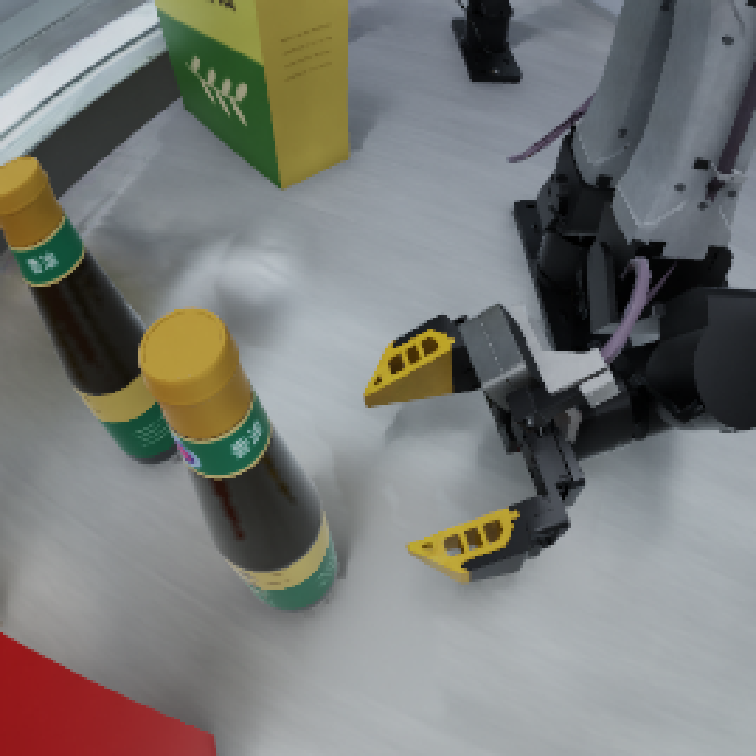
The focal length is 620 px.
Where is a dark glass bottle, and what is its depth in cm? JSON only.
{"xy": [259, 521], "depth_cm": 26.4}
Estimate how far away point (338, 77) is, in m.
0.532
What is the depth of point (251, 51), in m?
0.466
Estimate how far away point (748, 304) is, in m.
0.273
